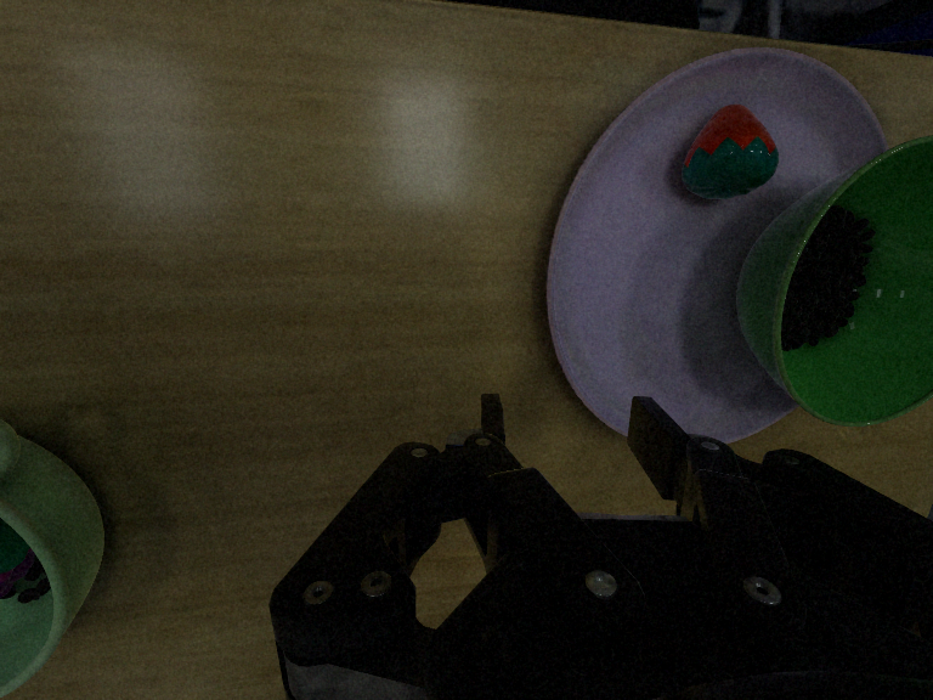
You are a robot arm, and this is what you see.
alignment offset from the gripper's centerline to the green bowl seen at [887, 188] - 8.3 inches right / 3.7 inches up
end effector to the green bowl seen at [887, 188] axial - 4.8 inches
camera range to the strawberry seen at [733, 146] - 8.5 inches
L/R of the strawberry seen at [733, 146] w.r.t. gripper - Right
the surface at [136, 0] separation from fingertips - 10.4 inches
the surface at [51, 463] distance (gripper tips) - 10.5 inches
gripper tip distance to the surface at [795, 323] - 8.7 inches
